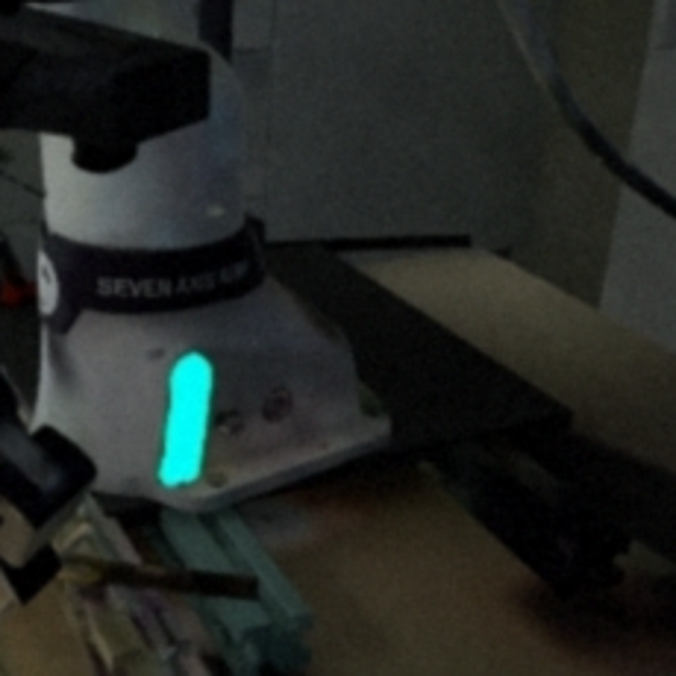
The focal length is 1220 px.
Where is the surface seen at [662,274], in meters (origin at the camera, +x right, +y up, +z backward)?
(0.454, 0.087, -1.790)

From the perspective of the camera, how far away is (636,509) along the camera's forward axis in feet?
2.555

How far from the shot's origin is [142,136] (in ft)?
1.102

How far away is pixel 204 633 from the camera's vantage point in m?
0.631

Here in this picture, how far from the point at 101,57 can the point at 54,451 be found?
11.4 centimetres

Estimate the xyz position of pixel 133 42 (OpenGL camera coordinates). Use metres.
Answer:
(-0.058, 0.083, -0.344)

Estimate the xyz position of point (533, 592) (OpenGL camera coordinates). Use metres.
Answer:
(0.108, -0.142, -0.689)

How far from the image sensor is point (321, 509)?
75.1 cm

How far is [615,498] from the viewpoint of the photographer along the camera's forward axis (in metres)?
0.790

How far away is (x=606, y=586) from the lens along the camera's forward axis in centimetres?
69.8

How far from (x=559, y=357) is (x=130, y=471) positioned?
0.426 m

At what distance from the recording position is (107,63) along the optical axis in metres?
0.329

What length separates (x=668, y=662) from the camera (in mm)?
643

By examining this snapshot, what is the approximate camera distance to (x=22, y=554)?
37.3cm
